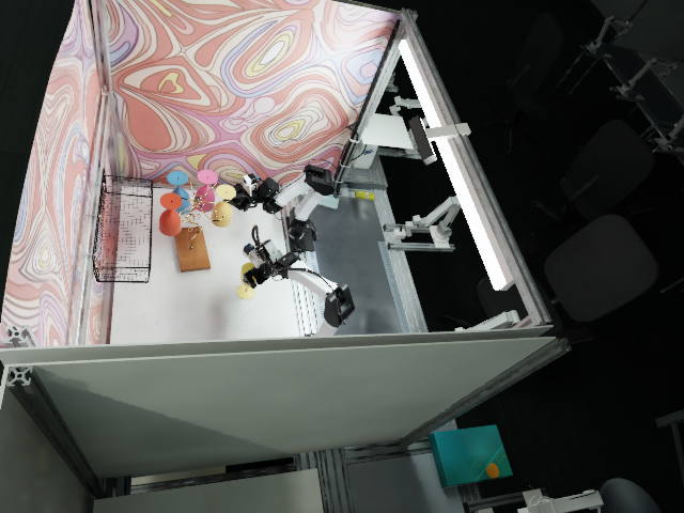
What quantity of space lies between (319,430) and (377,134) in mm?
1367

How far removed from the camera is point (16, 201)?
8.866ft

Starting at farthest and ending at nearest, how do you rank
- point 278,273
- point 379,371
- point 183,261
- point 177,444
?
point 183,261, point 278,273, point 177,444, point 379,371

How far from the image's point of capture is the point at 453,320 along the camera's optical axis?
3.050 m

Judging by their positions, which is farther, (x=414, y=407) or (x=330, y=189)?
(x=330, y=189)

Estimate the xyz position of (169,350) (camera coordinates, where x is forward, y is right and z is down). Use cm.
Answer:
(82.4, -30.2, 16.4)

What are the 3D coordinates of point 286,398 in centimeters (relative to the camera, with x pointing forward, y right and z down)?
(109.5, -12.8, 32.9)

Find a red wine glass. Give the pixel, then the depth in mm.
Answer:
(167, 223), 1740 mm

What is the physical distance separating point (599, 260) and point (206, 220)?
81.22 inches

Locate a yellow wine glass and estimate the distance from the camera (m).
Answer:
[226,190], 1.788 m

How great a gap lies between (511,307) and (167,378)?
89.91 inches

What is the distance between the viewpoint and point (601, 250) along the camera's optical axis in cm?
255.5

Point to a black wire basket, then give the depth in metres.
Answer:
(98, 216), 1.433 metres

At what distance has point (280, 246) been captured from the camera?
2.139m

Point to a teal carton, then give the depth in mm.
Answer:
(461, 466), 1761 mm

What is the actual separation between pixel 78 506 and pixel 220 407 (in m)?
0.621

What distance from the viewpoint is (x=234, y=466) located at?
2.273 metres

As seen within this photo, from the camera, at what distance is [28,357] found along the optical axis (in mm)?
745

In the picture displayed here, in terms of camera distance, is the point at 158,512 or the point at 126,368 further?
the point at 158,512

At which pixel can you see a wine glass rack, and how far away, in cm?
(188, 249), 196.2 cm

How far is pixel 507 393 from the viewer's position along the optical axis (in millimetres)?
2970

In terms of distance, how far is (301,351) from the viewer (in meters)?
0.868
